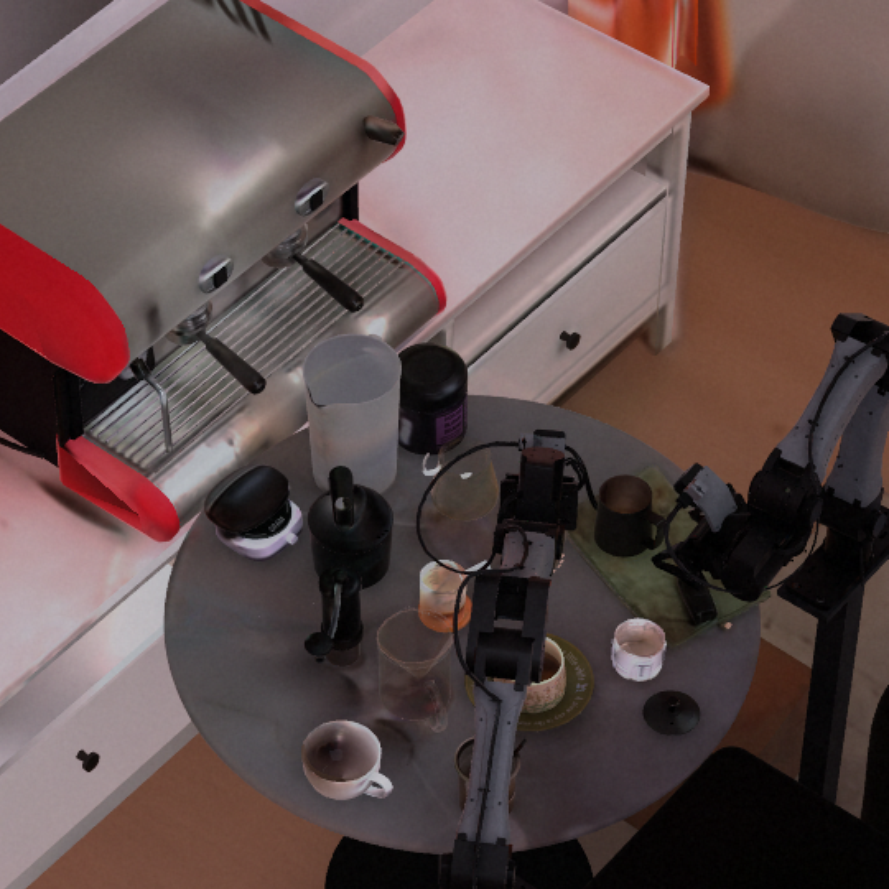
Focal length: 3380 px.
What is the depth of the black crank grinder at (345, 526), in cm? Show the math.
Actual size: about 11.2 cm
Endpoints: (307, 524), (391, 530)
Size in the image = sqrt((391 - 307)^2 + (530 - 524)^2) = 84 px
Depth = focal length * actual size / size in the image = 3380 * 11.2 / 84 = 450.7 cm
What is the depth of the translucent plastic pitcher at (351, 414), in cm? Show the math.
Actual size: about 12.1 cm
Endpoints: (308, 414), (397, 414)
Size in the image = 397 - 308 = 89 px
Depth = focal length * actual size / size in the image = 3380 * 12.1 / 89 = 459.5 cm
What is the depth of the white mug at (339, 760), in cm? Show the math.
Actual size: about 9.8 cm
Endpoints: (303, 762), (379, 758)
Size in the image = sqrt((379 - 303)^2 + (762 - 758)^2) = 76 px
Depth = focal length * actual size / size in the image = 3380 * 9.8 / 76 = 435.8 cm
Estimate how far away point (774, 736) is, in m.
4.93
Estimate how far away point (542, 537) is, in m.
4.25
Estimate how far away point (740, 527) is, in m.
4.25
